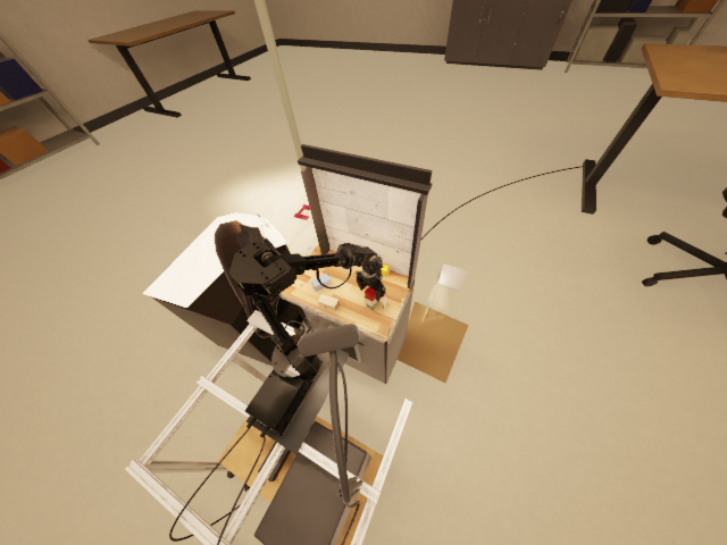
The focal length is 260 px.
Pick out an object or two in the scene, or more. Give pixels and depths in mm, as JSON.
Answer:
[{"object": "large box", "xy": [178, 287], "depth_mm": 979}]

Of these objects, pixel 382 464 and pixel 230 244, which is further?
pixel 230 244

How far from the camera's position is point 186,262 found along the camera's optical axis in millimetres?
1053

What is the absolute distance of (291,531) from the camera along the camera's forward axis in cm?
57.0

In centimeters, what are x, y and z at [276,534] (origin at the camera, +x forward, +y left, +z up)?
(56.9, 19.1, -57.6)

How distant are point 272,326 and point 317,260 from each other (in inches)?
6.04

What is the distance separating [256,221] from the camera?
117.7cm

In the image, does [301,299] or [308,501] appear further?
[301,299]

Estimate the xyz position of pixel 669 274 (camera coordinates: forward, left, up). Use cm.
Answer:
(131.6, -155.8, -0.9)

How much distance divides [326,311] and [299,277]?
17.6 cm

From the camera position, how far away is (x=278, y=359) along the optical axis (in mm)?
621

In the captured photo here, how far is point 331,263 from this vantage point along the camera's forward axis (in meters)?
0.522

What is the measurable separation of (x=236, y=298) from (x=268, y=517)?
63.0cm

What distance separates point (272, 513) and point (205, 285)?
0.744m

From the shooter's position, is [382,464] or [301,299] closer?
[382,464]

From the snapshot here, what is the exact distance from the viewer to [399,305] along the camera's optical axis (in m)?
0.814

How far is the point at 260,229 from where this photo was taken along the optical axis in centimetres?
114.3

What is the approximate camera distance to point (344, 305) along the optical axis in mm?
828
